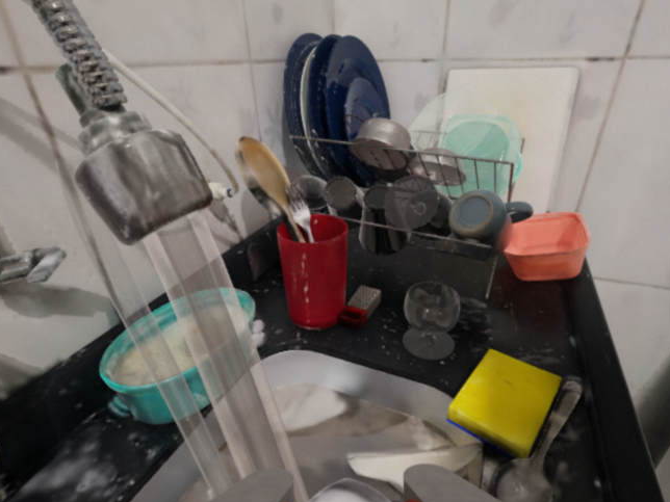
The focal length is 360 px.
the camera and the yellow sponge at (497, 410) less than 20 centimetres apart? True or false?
False

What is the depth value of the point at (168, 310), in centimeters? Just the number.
44.3

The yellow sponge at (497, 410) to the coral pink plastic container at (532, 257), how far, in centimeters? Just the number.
27.2

